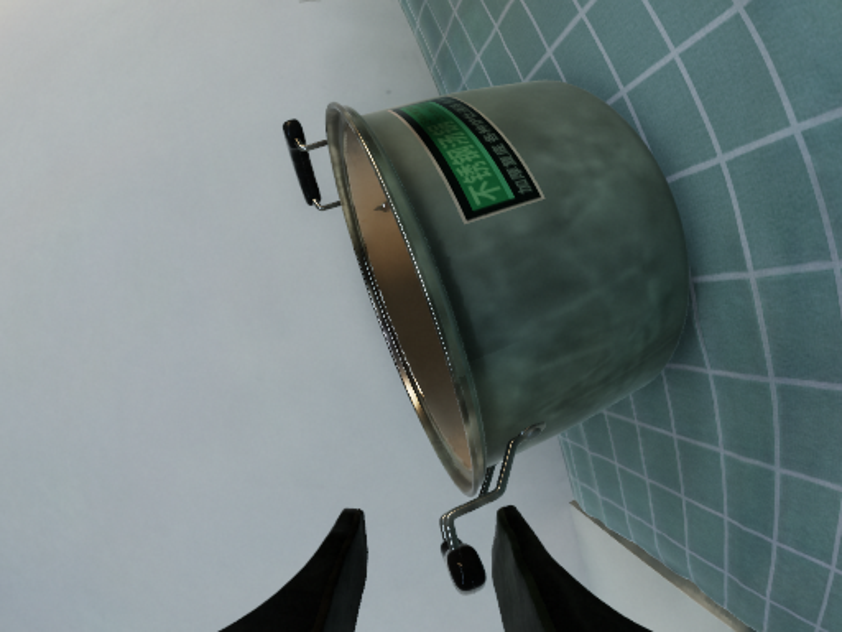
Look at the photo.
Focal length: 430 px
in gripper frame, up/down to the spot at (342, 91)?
Up by 208 millimeters.
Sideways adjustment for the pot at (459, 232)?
Right by 10 millimeters.
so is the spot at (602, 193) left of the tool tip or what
No.
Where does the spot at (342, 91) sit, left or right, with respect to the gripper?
Left.
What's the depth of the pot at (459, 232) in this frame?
140 millimeters.
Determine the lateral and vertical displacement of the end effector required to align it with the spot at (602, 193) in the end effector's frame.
Right by 68 millimeters, up by 101 millimeters.
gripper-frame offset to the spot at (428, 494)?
Right by 5 millimeters, down by 180 millimeters, forward by 237 millimeters.
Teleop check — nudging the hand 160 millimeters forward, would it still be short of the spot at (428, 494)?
Yes.
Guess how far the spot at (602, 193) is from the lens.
151 millimeters.
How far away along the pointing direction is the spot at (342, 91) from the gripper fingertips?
316 millimeters.
